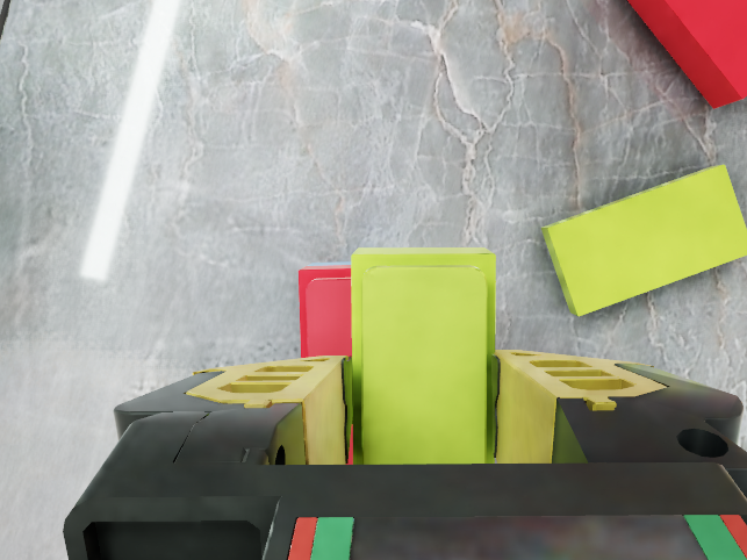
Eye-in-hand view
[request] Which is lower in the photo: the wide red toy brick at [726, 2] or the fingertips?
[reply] The fingertips are lower in the photo.
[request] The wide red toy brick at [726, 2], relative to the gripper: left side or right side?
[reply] Looks like right.
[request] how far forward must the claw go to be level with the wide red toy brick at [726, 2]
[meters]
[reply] Still 0.084m.
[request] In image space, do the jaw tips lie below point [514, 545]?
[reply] No.
